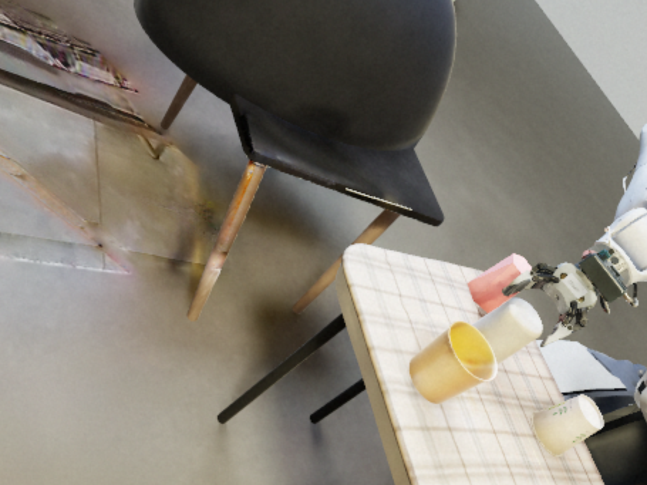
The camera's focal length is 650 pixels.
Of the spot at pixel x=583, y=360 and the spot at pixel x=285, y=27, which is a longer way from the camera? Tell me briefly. It's the spot at pixel x=583, y=360.
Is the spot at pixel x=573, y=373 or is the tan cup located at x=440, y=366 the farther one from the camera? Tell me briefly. Farther: the spot at pixel x=573, y=373
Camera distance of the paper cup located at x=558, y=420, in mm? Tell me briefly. It's 995 mm away.
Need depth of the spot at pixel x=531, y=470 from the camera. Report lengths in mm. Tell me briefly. I'd say 959 mm.
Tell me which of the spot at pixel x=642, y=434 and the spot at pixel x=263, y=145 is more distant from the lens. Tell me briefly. Farther: the spot at pixel x=642, y=434
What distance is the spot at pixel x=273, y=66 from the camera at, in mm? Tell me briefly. About 1154 mm from the camera.
